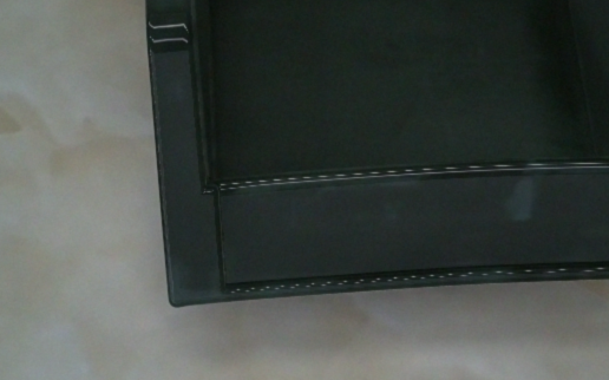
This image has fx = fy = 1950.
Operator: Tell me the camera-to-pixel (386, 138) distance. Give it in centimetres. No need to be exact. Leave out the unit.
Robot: 50
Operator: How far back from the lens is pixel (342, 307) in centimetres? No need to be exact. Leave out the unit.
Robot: 48
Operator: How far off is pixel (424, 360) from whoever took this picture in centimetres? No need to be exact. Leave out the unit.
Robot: 47
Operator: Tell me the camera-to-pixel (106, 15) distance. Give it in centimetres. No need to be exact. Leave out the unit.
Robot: 53
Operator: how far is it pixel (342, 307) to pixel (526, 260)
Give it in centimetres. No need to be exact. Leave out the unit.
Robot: 5
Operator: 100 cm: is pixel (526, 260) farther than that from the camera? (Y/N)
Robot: N
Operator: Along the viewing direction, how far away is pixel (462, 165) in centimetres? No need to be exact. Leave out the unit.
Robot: 45
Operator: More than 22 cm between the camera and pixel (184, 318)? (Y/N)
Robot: Y
